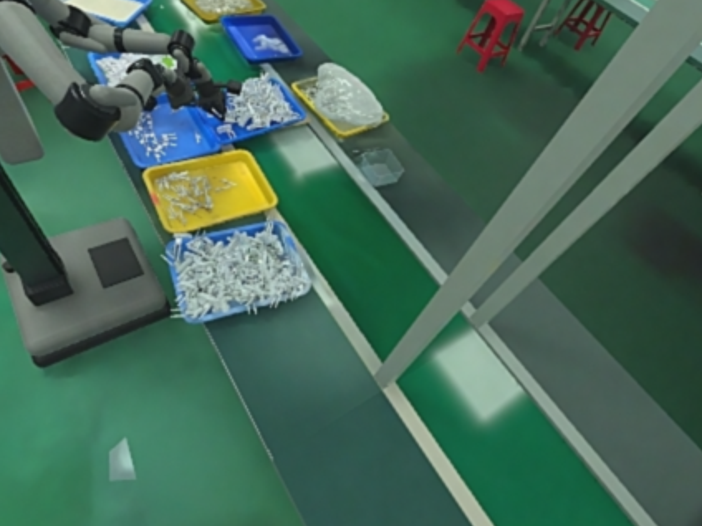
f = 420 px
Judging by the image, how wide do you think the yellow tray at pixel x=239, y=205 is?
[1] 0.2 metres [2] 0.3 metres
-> 2
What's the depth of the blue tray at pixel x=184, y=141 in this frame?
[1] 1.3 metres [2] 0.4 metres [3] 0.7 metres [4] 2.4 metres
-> 1
